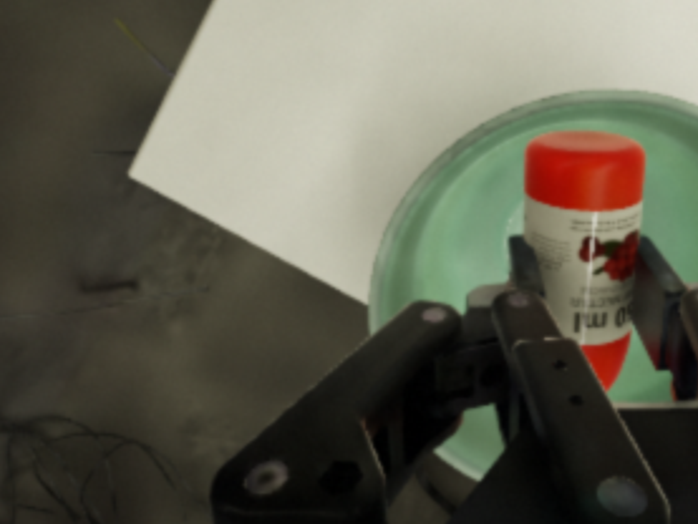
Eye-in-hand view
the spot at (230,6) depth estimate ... 0.27m
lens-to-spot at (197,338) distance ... 1.30m
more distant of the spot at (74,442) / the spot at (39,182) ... The spot at (74,442)
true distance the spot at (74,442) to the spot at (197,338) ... 0.37m
